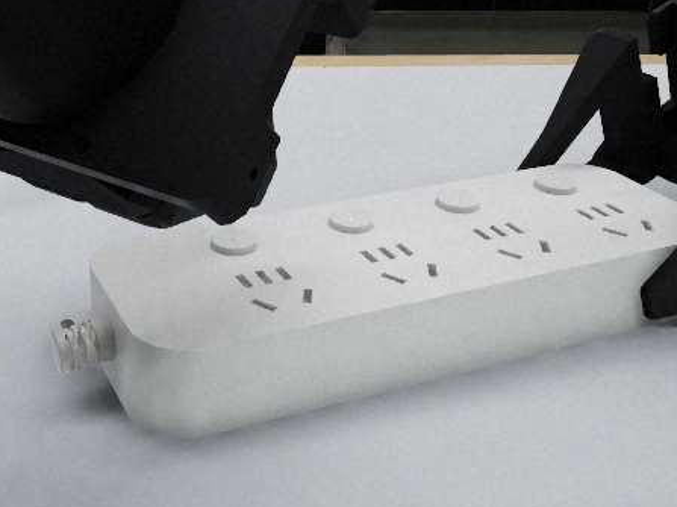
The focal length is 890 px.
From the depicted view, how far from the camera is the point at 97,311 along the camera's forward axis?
255 mm

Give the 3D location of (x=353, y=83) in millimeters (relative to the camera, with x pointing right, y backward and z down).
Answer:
(7, -536, -99)

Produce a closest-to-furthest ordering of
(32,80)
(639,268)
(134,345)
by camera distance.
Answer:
(32,80) → (134,345) → (639,268)

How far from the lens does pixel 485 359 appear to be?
0.915 ft

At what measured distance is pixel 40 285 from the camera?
0.983 ft

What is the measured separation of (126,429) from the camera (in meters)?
0.235

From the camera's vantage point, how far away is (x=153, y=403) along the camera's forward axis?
9.07 inches

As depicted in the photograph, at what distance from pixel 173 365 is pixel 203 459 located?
26 millimetres

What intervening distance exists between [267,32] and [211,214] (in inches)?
1.27

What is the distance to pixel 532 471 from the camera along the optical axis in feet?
0.780

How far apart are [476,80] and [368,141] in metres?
0.130

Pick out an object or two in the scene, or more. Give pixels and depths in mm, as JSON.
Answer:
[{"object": "white power strip", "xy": [273, 339], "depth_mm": 234}]

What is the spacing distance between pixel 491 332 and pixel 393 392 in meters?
0.036

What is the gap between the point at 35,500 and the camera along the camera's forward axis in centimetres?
20.6

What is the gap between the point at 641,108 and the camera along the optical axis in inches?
14.63

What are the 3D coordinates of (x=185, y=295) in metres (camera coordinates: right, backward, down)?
(-0.043, -0.246, 0.012)

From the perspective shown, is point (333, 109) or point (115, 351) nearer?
point (115, 351)

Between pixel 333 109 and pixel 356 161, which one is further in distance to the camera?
pixel 333 109
